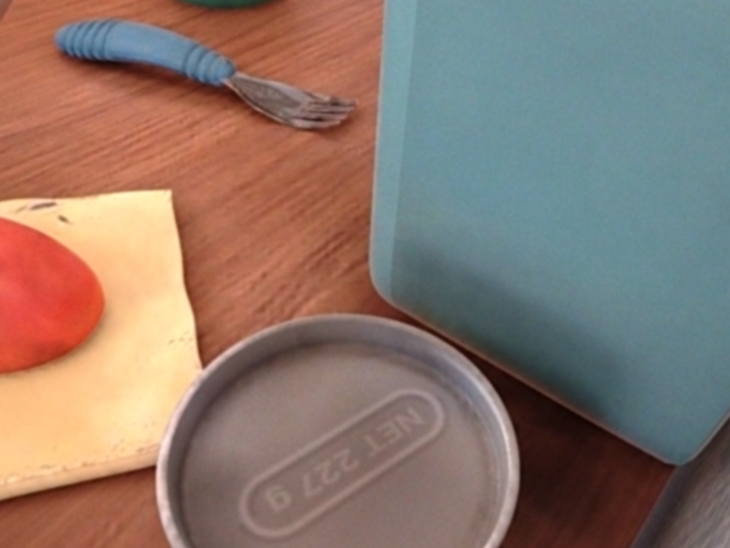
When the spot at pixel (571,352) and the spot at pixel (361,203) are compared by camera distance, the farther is the spot at pixel (361,203).
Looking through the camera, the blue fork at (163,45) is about two hundred ninety-eight millimetres away.
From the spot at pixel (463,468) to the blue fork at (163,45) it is two hundred thirty-seven millimetres.
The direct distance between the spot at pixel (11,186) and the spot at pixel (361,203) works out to one hundred twenty-five millimetres.
